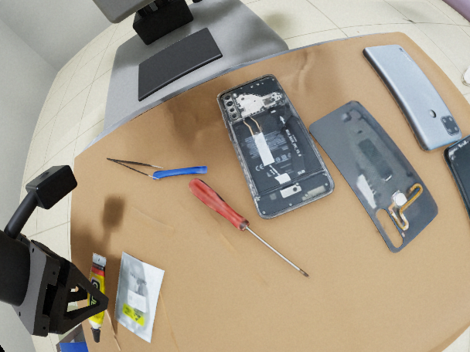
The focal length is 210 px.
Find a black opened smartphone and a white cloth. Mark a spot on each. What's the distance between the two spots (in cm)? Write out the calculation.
Black opened smartphone: at (270, 122), depth: about 21.2 cm
White cloth: at (465, 76), depth: about 39.2 cm
Offset in the image plane: about 79.8 cm
Depth offset = 39.2 - 21.2 = 18.0 cm
Straight-line distance = sqrt(offset in the image plane^2 + depth offset^2) = sqrt(79.8^2 + 18.0^2) = 81.8 cm
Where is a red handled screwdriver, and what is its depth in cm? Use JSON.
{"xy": [206, 191], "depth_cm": 19.5}
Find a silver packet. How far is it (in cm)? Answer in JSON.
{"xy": [144, 276], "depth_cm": 19.1}
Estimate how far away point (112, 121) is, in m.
0.39
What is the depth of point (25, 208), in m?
0.10
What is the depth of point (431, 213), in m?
0.15
